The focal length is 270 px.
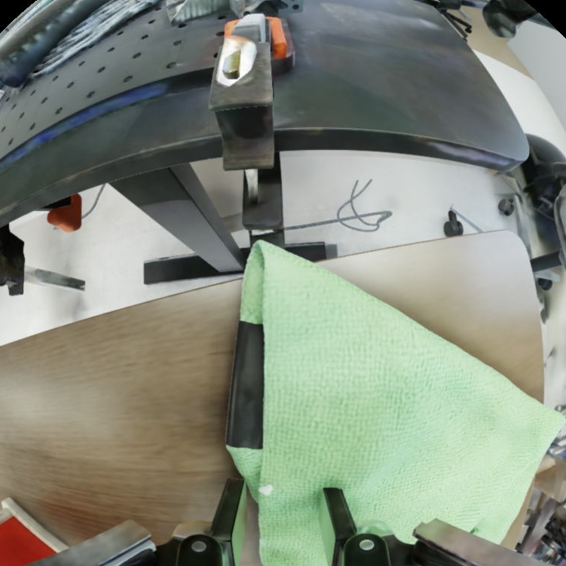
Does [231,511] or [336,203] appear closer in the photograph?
[231,511]

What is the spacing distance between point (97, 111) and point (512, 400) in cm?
26.0

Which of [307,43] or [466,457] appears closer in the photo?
[466,457]

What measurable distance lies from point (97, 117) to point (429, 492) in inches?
10.15

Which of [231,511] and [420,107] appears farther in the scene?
[420,107]

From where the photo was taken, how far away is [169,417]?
0.10 metres

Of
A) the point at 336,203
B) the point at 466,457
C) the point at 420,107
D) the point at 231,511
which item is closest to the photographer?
the point at 231,511

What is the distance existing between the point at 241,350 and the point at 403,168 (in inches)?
41.41

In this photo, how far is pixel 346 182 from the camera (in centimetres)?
88.7

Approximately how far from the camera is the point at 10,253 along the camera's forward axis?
6.63 inches

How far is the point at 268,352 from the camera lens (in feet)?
0.28

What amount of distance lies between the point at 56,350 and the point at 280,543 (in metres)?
0.14

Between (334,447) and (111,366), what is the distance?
0.323ft

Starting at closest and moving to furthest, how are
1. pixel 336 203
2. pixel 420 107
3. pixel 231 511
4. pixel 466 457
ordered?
1. pixel 231 511
2. pixel 466 457
3. pixel 420 107
4. pixel 336 203

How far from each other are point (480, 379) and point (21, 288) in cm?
36.0

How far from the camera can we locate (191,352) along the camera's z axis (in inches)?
3.96

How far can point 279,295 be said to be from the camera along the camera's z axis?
84 millimetres

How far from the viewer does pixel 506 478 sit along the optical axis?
8.4 cm

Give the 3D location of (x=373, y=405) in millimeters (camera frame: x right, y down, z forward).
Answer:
(32, 42, 83)

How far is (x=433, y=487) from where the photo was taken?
0.276 ft

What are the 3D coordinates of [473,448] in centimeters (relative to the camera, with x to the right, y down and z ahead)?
(9.1, 7.5, 8.7)

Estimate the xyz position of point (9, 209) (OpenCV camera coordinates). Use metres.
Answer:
(-0.172, -0.053, 0.104)

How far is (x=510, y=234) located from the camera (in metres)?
0.11
